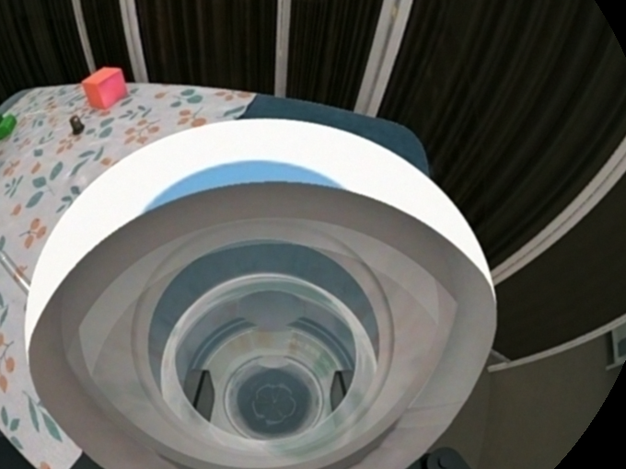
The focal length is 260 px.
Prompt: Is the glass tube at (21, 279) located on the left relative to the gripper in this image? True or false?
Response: true

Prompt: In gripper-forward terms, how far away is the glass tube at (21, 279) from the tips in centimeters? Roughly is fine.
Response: approx. 12 centimeters

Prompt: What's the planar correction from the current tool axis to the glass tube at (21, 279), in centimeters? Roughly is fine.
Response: left 32 centimeters and down 5 centimeters

